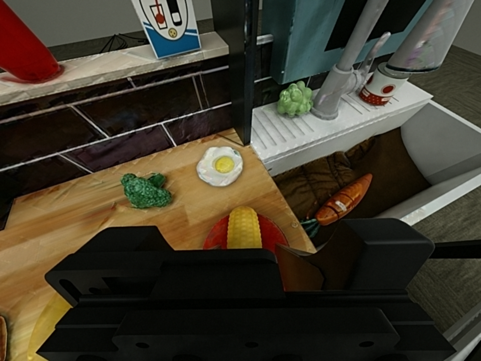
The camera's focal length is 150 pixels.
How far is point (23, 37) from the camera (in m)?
0.11
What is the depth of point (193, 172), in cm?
21.9
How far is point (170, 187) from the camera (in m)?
0.21
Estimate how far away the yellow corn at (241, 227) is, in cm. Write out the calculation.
Physical size ≈ 3.3 cm
Endpoints: (227, 227), (259, 227)
Apparent size = 259 - 227 = 32 px
Distance from the camera = focal length · physical size / apparent size = 150 · 3.3 / 32 = 15.5 cm
